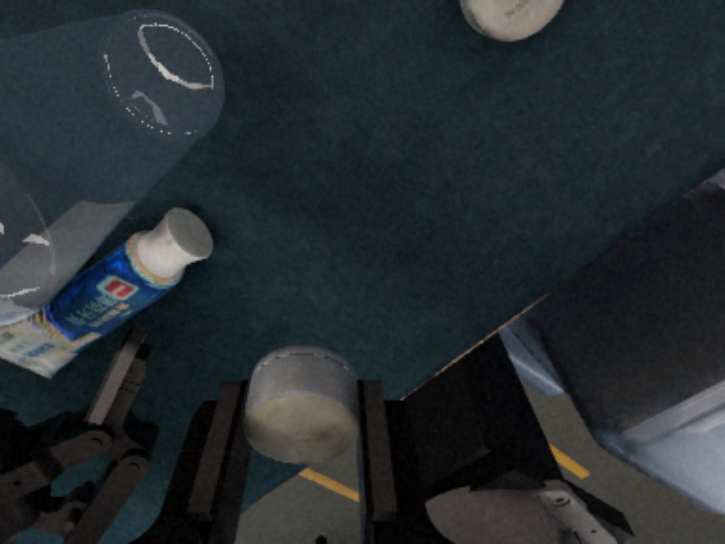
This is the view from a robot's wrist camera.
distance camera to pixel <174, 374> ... 314 mm
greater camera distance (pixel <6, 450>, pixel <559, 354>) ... Pixel <559, 354>
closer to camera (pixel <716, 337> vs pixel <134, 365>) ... Pixel <134, 365>
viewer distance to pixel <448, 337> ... 304 mm
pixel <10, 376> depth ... 307 mm
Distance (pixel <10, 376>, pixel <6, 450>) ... 196 mm
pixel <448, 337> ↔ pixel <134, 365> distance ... 207 mm
